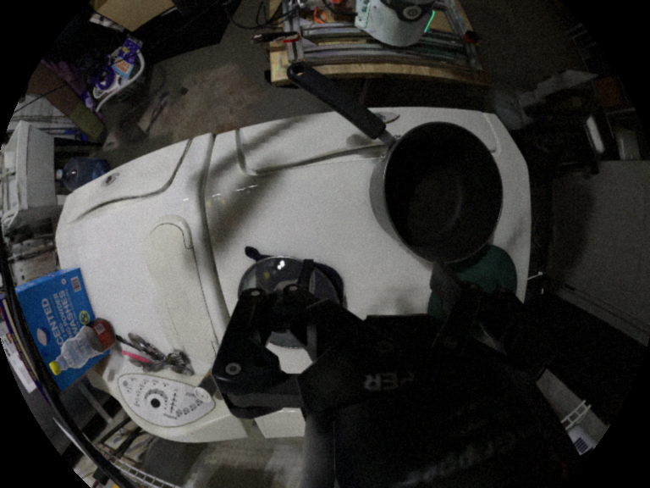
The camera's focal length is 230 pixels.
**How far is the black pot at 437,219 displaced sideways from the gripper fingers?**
Right by 6 in

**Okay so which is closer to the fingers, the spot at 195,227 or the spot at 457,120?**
The spot at 195,227

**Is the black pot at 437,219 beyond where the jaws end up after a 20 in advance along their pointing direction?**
No

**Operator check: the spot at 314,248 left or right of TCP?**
Left

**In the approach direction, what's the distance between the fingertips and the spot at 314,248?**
8 in

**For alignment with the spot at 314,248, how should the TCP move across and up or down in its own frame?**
Left by 2 in / down by 3 in

